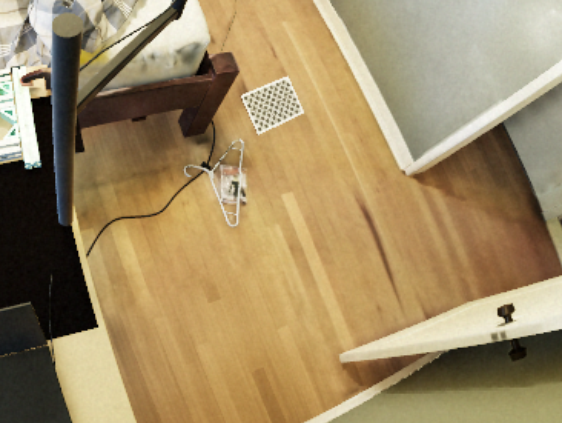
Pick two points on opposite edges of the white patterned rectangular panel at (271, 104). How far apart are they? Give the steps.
Actual span ≈ 19.3 cm
Edge pixels: (264, 86), (280, 123)
Apparent span = √((280 - 264)² + (123 - 86)²) = 40 px
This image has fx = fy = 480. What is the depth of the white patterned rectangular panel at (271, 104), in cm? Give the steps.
Depth = focal length × actual span / apparent span = 480 × 19.3 / 40 = 231.6 cm
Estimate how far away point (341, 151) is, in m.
2.339
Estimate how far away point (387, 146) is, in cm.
246.4
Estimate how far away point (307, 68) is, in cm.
245.9
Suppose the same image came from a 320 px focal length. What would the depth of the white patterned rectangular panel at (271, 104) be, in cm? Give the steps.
Depth = focal length × actual span / apparent span = 320 × 19.3 / 40 = 154.4 cm
